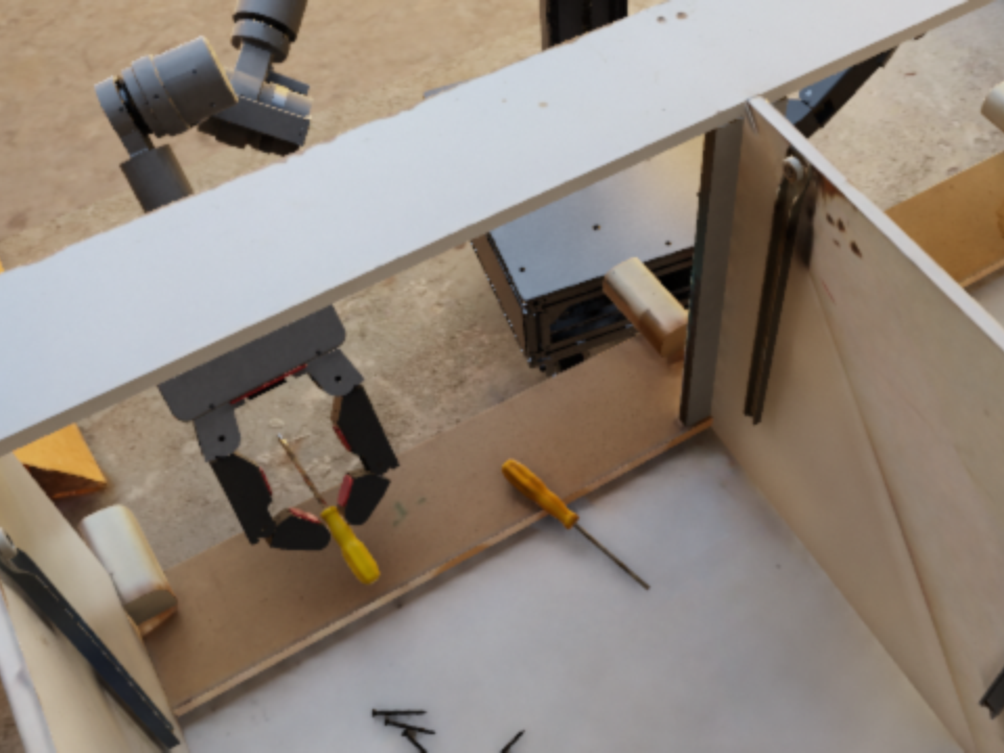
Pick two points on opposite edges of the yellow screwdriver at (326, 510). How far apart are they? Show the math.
True size ≈ 17.6 cm
Edge pixels: (278, 438), (374, 582)
Size in the image = sqrt((374 - 278)^2 + (582 - 438)^2) = 173 px
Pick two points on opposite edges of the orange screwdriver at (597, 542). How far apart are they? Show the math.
True size ≈ 19.9 cm
Edge pixels: (504, 463), (649, 587)
Size in the image = sqrt((649 - 504)^2 + (587 - 463)^2) = 191 px
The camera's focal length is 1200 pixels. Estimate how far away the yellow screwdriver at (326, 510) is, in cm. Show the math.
Distance = focal length * true size / size in the image = 1200 * 17.6 / 173 = 122.1 cm
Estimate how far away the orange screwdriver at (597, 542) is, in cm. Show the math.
Distance = focal length * true size / size in the image = 1200 * 19.9 / 191 = 125.0 cm
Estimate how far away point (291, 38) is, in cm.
139.6
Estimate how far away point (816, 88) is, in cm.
124.3
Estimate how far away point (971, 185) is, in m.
1.543
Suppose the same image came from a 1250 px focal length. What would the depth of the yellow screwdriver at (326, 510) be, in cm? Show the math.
Distance = focal length * true size / size in the image = 1250 * 17.6 / 173 = 127.2 cm
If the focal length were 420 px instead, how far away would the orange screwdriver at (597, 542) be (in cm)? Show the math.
Distance = focal length * true size / size in the image = 420 * 19.9 / 191 = 43.8 cm
